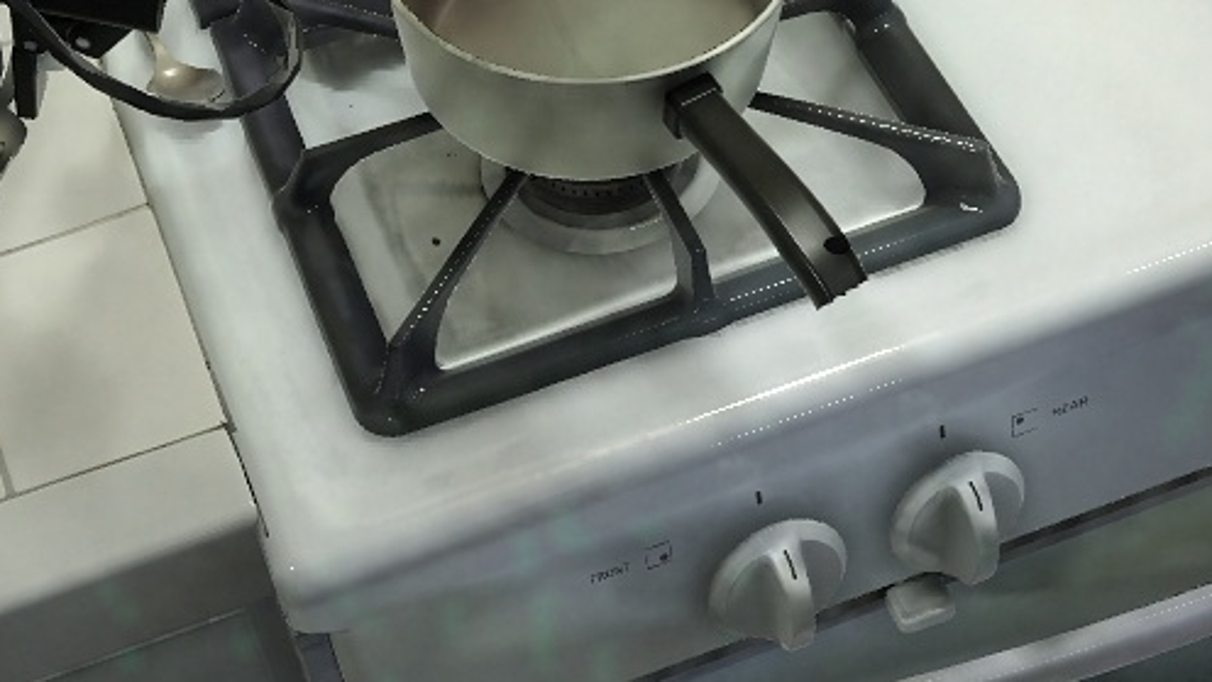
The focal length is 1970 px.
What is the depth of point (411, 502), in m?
0.68
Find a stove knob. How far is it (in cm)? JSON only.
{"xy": [775, 558], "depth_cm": 70.7}
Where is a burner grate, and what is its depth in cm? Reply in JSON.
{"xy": [387, 375], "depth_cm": 69.3}
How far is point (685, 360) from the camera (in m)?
0.71
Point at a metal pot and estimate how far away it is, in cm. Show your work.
Position in the image: (643, 40)
Edge pixels: (425, 104), (774, 36)
Size in pixels = √((774 - 425)² + (104 - 36)²) = 356 px
True size ≈ 12.9 cm
Depth = focal length × true size / size in pixels = 1970 × 12.9 / 356 = 71.4 cm
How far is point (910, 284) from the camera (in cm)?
72.1
